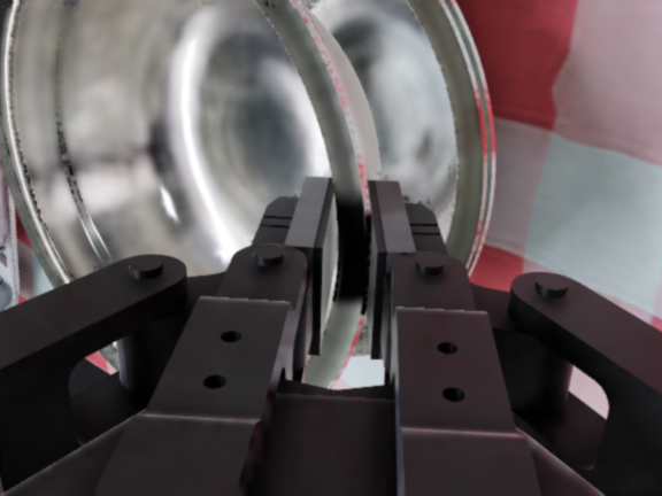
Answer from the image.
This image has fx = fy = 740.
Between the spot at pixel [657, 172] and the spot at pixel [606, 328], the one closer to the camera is the spot at pixel [606, 328].
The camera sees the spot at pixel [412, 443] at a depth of 0.07 m.
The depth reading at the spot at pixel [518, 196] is 0.22 m.
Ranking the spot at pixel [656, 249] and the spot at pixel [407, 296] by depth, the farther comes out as the spot at pixel [656, 249].
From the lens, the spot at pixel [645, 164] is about 0.19 m away.
